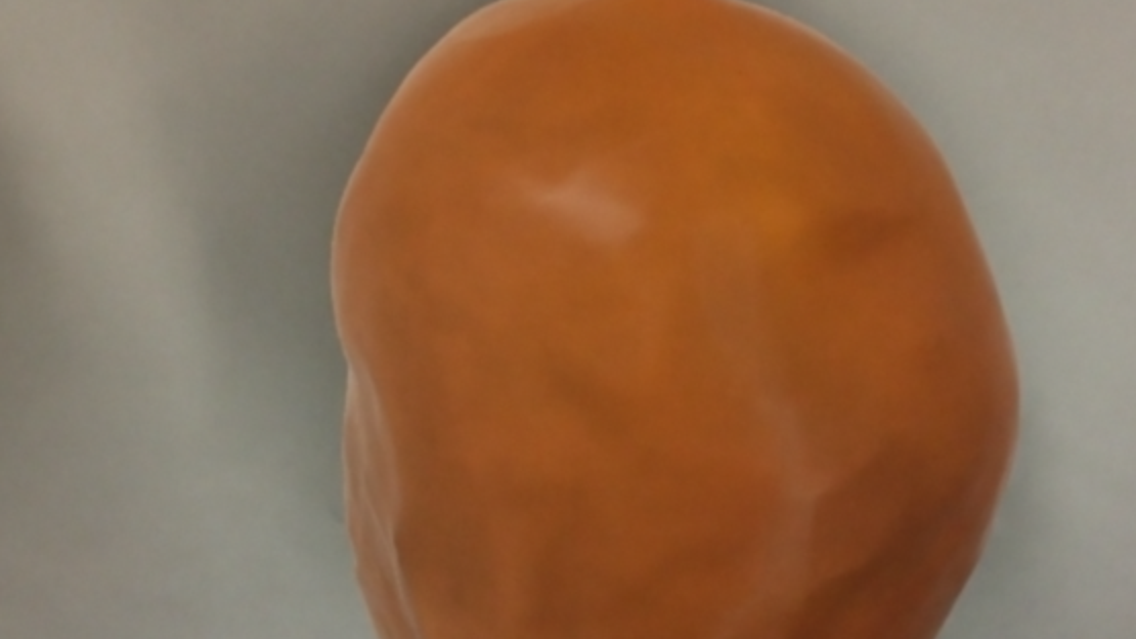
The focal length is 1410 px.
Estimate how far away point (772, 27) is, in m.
0.113
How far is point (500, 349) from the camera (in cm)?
10.6
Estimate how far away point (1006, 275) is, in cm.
16.2
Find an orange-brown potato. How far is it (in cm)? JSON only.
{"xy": [709, 306], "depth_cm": 10.3}
